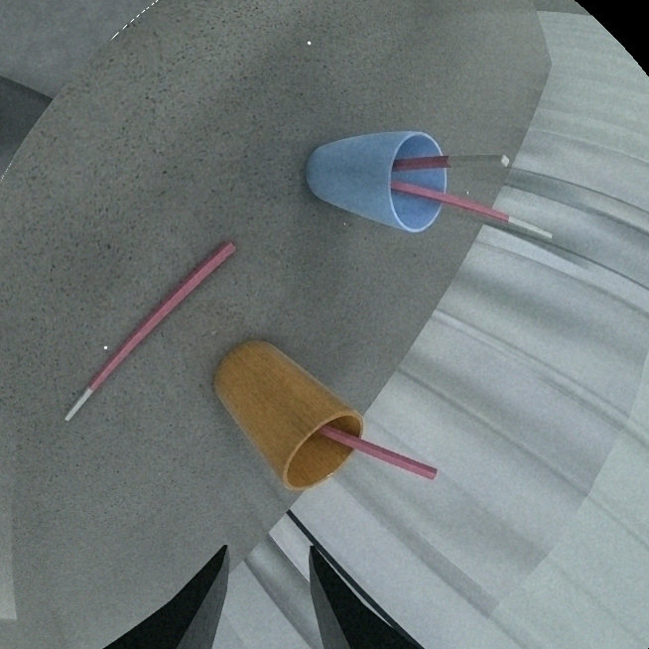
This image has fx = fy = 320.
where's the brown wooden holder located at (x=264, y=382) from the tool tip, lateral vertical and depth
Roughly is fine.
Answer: Left by 1 centimeter / up by 0 centimeters / forward by 16 centimeters
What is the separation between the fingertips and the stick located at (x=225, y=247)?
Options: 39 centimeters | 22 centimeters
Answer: 22 centimeters
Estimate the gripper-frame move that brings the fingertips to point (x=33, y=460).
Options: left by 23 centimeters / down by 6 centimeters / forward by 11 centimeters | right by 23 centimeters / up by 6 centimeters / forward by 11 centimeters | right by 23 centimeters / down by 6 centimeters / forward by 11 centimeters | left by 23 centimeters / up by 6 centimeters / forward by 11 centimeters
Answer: left by 23 centimeters / down by 6 centimeters / forward by 11 centimeters
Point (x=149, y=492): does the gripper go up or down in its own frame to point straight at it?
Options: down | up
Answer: down
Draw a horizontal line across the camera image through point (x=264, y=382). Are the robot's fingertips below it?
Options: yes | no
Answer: yes
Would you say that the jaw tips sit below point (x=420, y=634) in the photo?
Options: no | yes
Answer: no
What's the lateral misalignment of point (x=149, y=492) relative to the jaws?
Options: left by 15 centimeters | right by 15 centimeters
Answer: left by 15 centimeters
